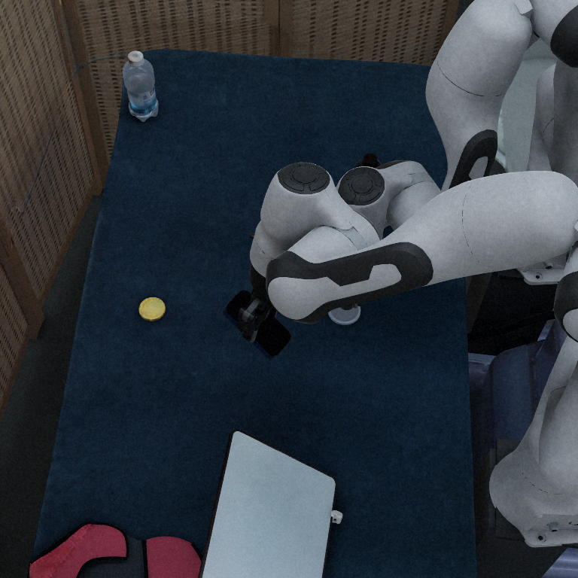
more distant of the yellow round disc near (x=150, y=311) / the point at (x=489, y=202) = yellow round disc near (x=150, y=311)
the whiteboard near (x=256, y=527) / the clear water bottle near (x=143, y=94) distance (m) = 0.9
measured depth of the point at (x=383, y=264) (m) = 1.1
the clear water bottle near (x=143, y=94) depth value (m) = 1.9
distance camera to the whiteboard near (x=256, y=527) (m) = 1.4
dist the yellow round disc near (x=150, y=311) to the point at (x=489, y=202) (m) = 0.9
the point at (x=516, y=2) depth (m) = 1.3
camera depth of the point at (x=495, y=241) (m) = 1.1
